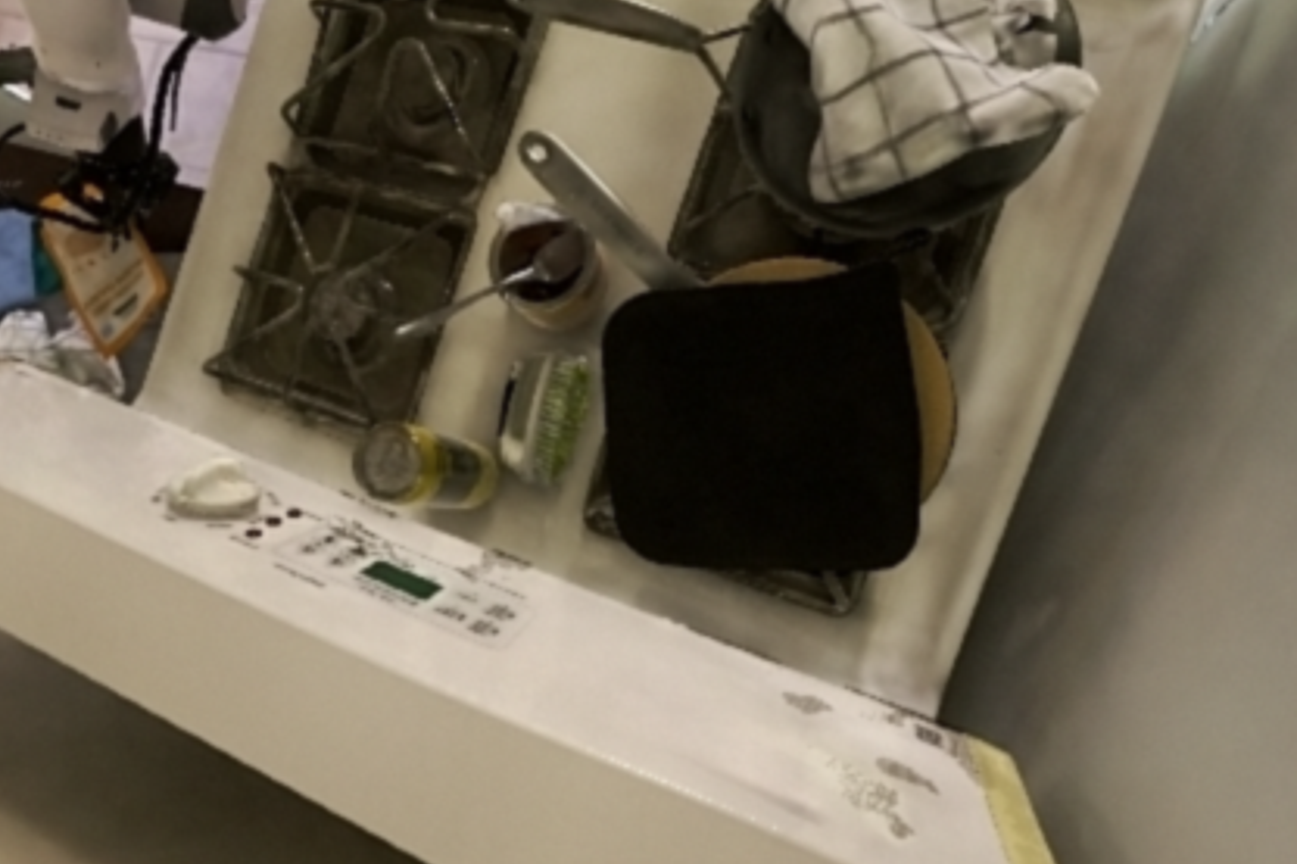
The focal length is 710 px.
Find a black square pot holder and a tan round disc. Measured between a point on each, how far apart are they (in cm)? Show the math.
Black square pot holder: at (777, 506), depth ~ 40.8 cm
Tan round disc: at (936, 435), depth ~ 39.9 cm
Offset across the image ~ 9.5 cm
Depth offset = 40.8 - 39.9 = 0.9 cm
Straight-line distance = sqrt(offset across the image**2 + depth offset**2) = sqrt(9.5**2 + 0.9**2) = 9.5 cm
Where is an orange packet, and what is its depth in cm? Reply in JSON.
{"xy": [95, 276], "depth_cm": 87.4}
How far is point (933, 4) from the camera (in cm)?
45.4
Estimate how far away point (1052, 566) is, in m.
0.478
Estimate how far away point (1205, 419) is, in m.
0.363
